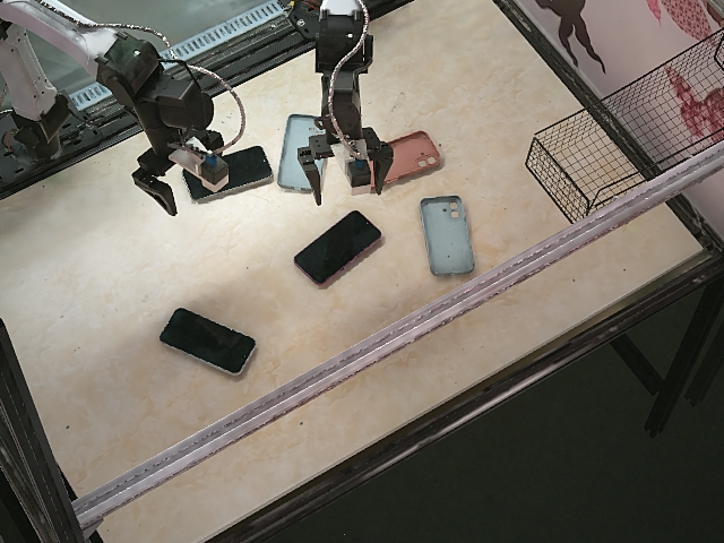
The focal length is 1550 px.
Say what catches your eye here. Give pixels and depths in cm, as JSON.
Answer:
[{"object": "black phone", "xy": [351, 230], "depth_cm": 259.2}, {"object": "grey-blue phone case", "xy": [445, 247], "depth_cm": 259.1}, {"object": "pink phone case", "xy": [406, 147], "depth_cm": 268.7}]

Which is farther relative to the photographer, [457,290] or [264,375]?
[264,375]

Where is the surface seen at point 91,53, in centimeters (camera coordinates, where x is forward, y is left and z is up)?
(224.4, 39.3, 31.6)

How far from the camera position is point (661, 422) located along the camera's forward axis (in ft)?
10.509

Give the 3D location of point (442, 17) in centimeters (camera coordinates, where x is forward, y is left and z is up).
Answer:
(283.5, -14.8, 46.5)

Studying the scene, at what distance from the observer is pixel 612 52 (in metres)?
2.720

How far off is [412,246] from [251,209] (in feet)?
0.914

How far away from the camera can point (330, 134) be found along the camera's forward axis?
2.362 meters

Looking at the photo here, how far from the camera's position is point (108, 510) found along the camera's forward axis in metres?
1.905

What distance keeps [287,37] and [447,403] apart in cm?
76.2

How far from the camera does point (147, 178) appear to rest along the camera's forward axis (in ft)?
7.786

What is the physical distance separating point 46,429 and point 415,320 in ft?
2.259

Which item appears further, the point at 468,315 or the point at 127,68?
the point at 468,315

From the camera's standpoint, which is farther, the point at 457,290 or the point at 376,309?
the point at 376,309

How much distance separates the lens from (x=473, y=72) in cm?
277.5

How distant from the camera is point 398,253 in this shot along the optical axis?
258.4 cm

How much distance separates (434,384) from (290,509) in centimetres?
30.7

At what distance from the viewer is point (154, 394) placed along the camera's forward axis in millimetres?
2442
